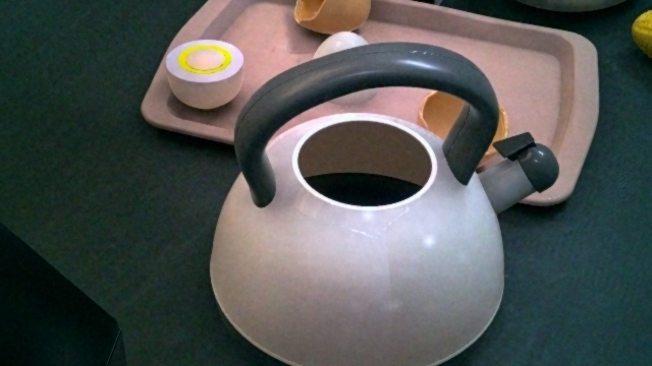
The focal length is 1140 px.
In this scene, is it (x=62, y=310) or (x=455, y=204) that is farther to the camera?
(x=455, y=204)

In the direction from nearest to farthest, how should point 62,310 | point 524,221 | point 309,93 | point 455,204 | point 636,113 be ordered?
point 62,310, point 309,93, point 455,204, point 524,221, point 636,113

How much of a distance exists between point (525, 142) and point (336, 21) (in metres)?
0.189

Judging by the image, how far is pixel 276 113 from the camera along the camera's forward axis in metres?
0.416

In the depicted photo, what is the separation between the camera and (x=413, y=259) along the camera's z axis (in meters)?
0.429

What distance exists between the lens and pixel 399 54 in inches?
16.47

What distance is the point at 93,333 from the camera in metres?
0.210

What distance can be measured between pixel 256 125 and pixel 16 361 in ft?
0.765

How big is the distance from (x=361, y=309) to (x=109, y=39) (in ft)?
0.909

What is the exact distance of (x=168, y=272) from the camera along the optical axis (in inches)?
19.70

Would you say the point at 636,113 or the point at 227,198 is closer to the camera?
the point at 227,198

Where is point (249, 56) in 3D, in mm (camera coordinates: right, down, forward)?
(-42, -69, 623)

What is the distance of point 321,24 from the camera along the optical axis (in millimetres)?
622

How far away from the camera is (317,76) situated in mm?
415

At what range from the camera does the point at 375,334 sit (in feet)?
1.419

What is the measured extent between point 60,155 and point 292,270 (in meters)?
0.179

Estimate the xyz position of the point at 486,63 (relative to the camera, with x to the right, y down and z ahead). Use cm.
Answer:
(8.8, -6.6, 62.6)
